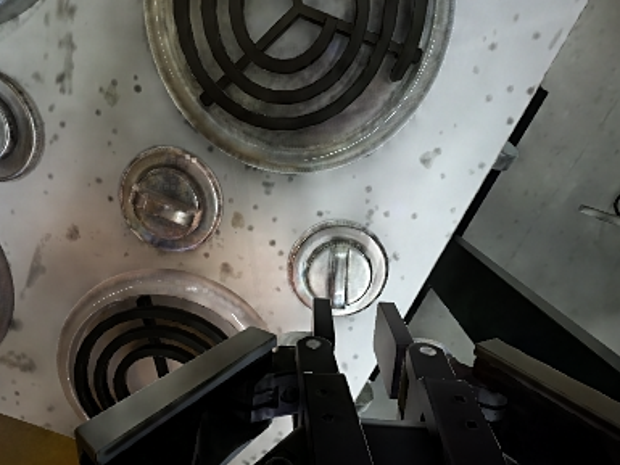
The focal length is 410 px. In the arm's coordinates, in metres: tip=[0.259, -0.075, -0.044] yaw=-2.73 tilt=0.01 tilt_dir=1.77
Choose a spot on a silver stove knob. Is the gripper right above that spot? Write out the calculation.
Silver stove knob: pixel (327, 264)
Spot straight below the gripper: (344, 284)
Error right in the picture ≈ -0.008 m
Error up in the picture ≈ 0.007 m
Picture right, in the arm's axes = (cos(yaw), sin(yaw)) = (cos(-2.73), sin(-2.73)) = (-0.916, -0.400)
Picture up, in the arm's axes = (-sin(yaw), cos(yaw)) = (0.400, -0.916)
Move = error right × picture right + error up × picture up = -0.008 × (-0.916, -0.400) + 0.007 × (0.400, -0.916) = (0.010, -0.003) m
Goal = tip + move = (0.259, -0.075) + (0.010, -0.003) = (0.269, -0.078) m
Distance to move = √(0.010² + (-0.003)²) = 0.010 m
Lined up (within 0.02 m)? 0.010 < 0.02, so yes
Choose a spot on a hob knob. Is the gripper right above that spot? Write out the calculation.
Hob knob: pixel (169, 213)
Spot straight below the gripper: (344, 284)
Error right in the picture ≈ -0.087 m
Error up in the picture ≈ 0.031 m
Picture right, in the arm's axes = (cos(yaw), sin(yaw)) = (cos(-2.73), sin(-2.73)) = (-0.916, -0.400)
Picture up, in the arm's axes = (-sin(yaw), cos(yaw)) = (0.400, -0.916)
Move = error right × picture right + error up × picture up = -0.087 × (-0.916, -0.400) + 0.031 × (0.400, -0.916) = (0.092, 0.006) m
Goal = tip + move = (0.259, -0.075) + (0.092, 0.006) = (0.351, -0.069) m
Distance to move = √(0.092² + 0.006²) = 0.092 m
Lined up (within 0.02 m)? 0.092 ≥ 0.02, so no
